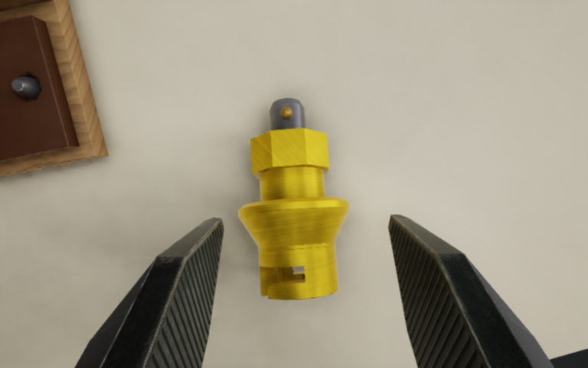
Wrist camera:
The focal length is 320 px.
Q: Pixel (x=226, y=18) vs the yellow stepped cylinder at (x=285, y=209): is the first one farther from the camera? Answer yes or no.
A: Yes
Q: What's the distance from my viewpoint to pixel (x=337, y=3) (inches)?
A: Around 5.5 in
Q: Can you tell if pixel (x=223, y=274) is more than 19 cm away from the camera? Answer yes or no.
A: No
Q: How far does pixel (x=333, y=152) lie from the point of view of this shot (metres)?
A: Around 0.146 m
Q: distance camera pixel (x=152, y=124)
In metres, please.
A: Around 0.145 m
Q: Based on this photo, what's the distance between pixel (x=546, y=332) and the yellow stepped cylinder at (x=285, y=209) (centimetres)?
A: Around 15.0 cm
